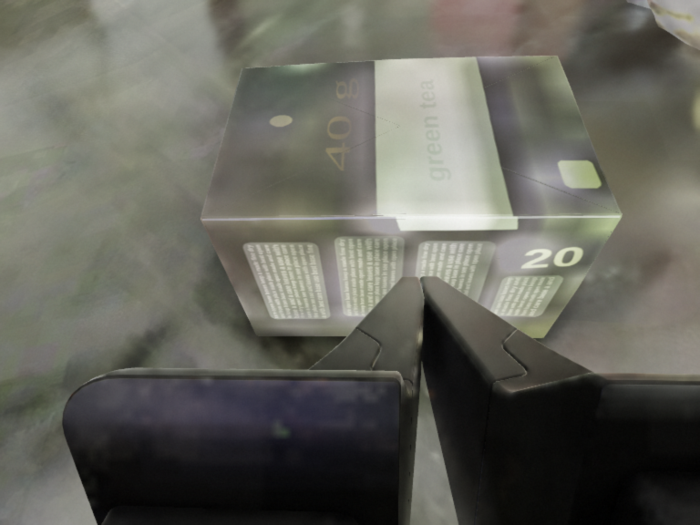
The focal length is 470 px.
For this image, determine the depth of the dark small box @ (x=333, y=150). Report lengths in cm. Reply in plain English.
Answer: The camera is separated from the dark small box @ (x=333, y=150) by 16.0cm.
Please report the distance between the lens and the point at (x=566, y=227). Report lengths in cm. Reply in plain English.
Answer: In this image, the depth of the point at (x=566, y=227) is roughly 14.4cm.
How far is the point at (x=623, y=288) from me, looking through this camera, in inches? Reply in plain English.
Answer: From the viewpoint of this photo, the point at (x=623, y=288) is 8.8in away.
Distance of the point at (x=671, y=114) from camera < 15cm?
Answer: no
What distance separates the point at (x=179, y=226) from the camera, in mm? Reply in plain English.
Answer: The z-distance from the camera to the point at (x=179, y=226) is 261mm.
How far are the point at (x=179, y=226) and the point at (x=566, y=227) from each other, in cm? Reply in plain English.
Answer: The direct distance between the point at (x=179, y=226) and the point at (x=566, y=227) works out to 20.1cm.
